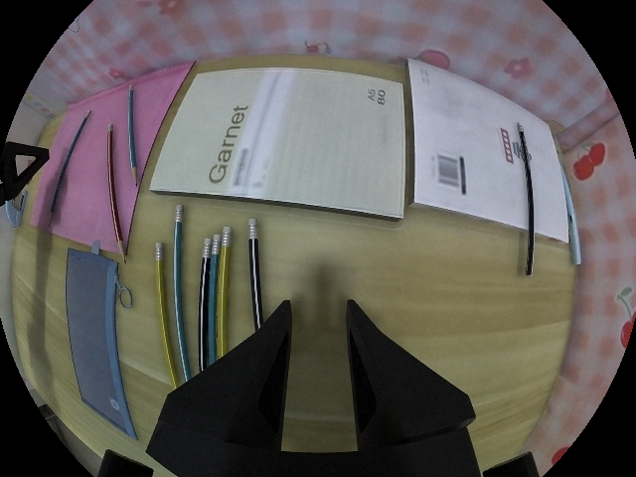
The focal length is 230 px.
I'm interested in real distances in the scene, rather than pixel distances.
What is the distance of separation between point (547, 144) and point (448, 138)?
0.19 meters

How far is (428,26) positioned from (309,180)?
198 mm

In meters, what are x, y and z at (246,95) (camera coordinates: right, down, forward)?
(-0.063, -0.125, 0.164)

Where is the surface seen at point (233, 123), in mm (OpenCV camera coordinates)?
(-70, -94, 160)

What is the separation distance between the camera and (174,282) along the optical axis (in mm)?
150

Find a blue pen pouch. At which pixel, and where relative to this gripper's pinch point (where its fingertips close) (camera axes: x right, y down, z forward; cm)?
(88, 301), offset (-24.4, 3.2, 3.4)

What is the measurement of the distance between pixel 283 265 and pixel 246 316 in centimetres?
4.8

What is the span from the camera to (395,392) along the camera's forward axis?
0.139ft

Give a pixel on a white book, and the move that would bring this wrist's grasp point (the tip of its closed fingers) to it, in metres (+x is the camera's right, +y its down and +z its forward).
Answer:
[453, 110], offset (0.132, -0.160, 0.058)

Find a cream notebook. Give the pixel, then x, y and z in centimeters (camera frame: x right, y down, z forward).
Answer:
(286, 159), at (-2.3, -5.7, 15.6)

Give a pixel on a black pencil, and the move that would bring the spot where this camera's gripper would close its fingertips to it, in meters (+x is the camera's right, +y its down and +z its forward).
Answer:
(252, 251), offset (-0.046, -0.026, 0.044)

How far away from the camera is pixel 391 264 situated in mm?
161

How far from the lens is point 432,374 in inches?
1.82

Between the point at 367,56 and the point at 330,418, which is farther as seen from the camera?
the point at 367,56

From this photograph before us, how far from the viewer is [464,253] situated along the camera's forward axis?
16.2 centimetres

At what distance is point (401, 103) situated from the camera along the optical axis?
165 mm

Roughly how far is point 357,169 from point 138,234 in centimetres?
19.8

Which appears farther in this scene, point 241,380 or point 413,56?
point 413,56

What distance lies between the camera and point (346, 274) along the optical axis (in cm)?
15.9

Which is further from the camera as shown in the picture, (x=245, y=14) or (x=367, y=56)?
(x=367, y=56)

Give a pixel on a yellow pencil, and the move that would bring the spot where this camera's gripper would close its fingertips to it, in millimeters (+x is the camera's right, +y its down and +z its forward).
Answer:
[160, 299], offset (-128, 14, 38)

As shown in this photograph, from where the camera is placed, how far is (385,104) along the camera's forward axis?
16.4 centimetres
